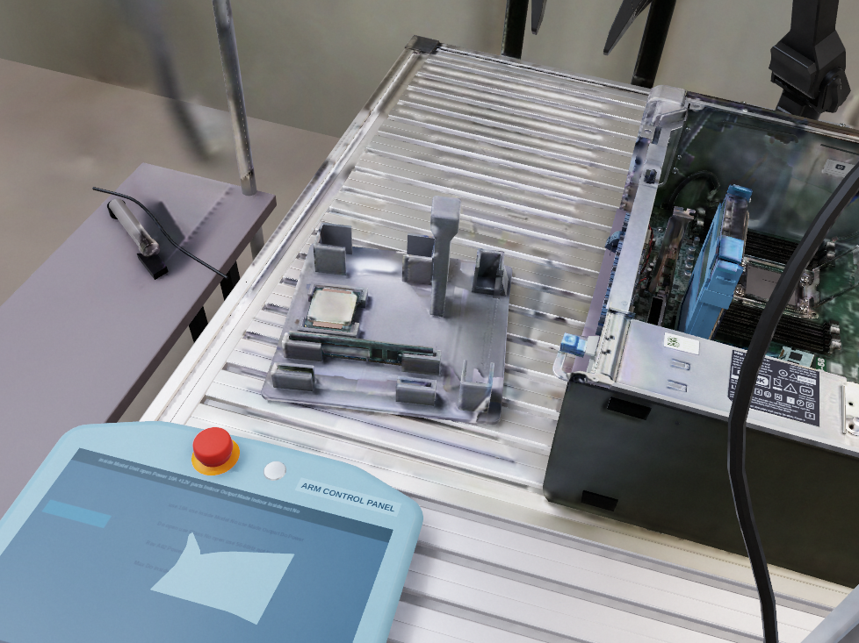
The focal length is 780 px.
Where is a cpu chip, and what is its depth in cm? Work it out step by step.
Pixel: (322, 315)
Endpoints: (309, 307), (354, 312)
Span in pixels = √((354 - 309)² + (312 - 307)²) = 45 px
Actual span ≈ 4.4 cm
Depth = focal length · actual span / span in pixels = 780 · 4.4 / 45 = 76.3 cm
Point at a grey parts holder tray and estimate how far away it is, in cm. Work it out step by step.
Pixel: (454, 300)
Endpoints: (294, 291), (508, 315)
Span in pixels = √((508 - 294)² + (315 - 291)²) = 215 px
Actual span ≈ 22.0 cm
Depth = focal length · actual span / span in pixels = 780 · 22.0 / 215 = 79.8 cm
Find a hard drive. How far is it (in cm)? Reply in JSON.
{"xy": [721, 275], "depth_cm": 61.2}
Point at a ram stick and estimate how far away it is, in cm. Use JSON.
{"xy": [369, 352], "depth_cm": 73.1}
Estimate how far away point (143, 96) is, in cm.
212.3
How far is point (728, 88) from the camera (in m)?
1.73
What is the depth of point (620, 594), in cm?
62.0
